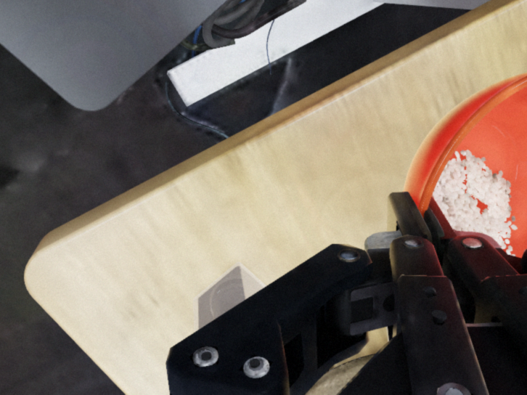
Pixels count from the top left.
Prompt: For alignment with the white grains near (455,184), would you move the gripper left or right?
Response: right

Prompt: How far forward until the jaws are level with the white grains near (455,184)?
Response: 0.035 metres

